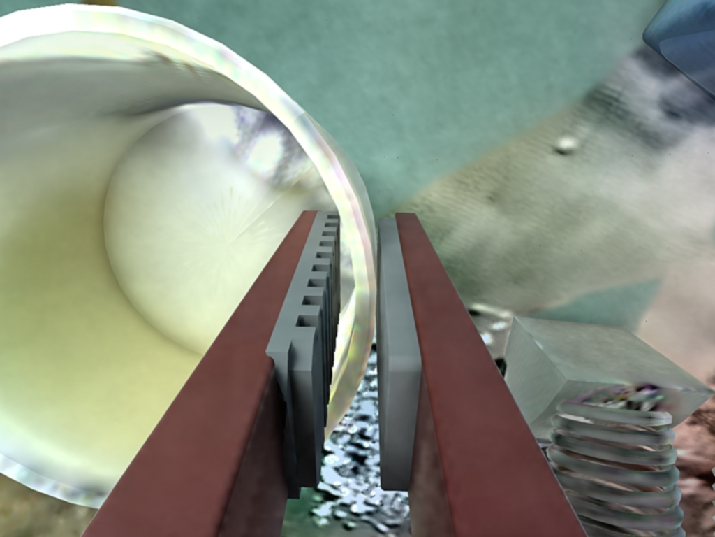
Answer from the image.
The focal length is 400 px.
[request] I want to know how far the spot at pixel (6, 409) is from the spot at pixel (665, 434). Answer in cm. No need to be exact.
[reply] 15 centimetres
[request] what is distance of the spot at pixel (6, 436) to the camera
Answer in cm. No need to be exact.
[reply] 7 centimetres
[request] ok so the spot at pixel (584, 463) and the spot at pixel (6, 409), which one is further away from the camera in this shot
[reply] The spot at pixel (584, 463)
[request] does the spot at pixel (92, 412) exceed 10 centimetres in distance from the camera
Answer yes or no.
[reply] No
